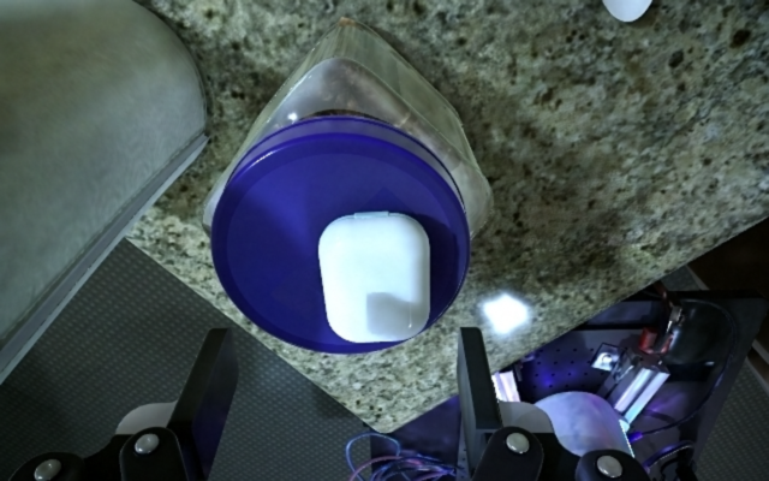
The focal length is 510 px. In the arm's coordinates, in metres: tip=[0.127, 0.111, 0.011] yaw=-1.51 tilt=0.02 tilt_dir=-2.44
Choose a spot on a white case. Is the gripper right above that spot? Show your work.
White case: pixel (356, 278)
Going straight down, the gripper lands at: (354, 264)
Offset right in the image ≈ 0.001 m
Offset up in the image ≈ -0.007 m
Image right, in the arm's axes = (cos(yaw), sin(yaw)) = (cos(-1.51), sin(-1.51)) = (0.061, -0.998)
Image up, in the arm's axes = (-sin(yaw), cos(yaw)) = (0.998, 0.061)
Move = offset right · image right + offset up · image up = 0.001 · (0.061, -0.998) + (-0.007) · (0.998, 0.061) = (-0.007, -0.001) m
Target = tip + move = (0.127, 0.111) + (-0.007, -0.001) = (0.120, 0.110) m
Distance to move = √((-0.007)² + (-0.001)²) = 0.007 m
Lined up (within 0.02 m)? 0.007 < 0.02, so yes
